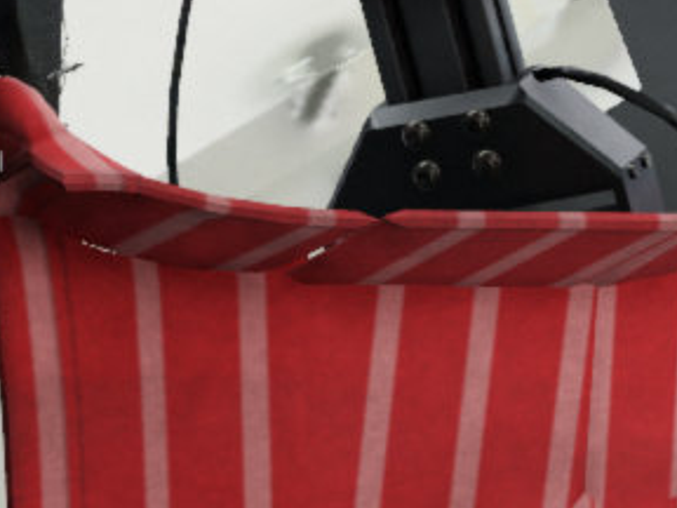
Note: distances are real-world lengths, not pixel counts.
Q: How much is the distance from the point at (638, 443) to the point at (88, 321)? Round it.
A: ~16 cm
Q: What is the depth value of the point at (193, 219)? Round it.
A: ~158 cm
Q: What's the spatial distance between the point at (485, 269) and the point at (356, 372)? Round it.
A: ~4 cm
Q: Is the point at (429, 194) more in the foreground than the point at (638, 443)? Write 1 for yes and 0 for no.
A: 0
Q: Please report the distance between the lens and the point at (88, 321). Round it.
A: ~163 cm
Q: Quick one: depth of the point at (99, 229)? Round it.
A: ~161 cm
Q: Find the depth of the point at (485, 269). Round it.
A: ~164 cm
Q: depth of the point at (356, 372)
Round it.
A: ~166 cm
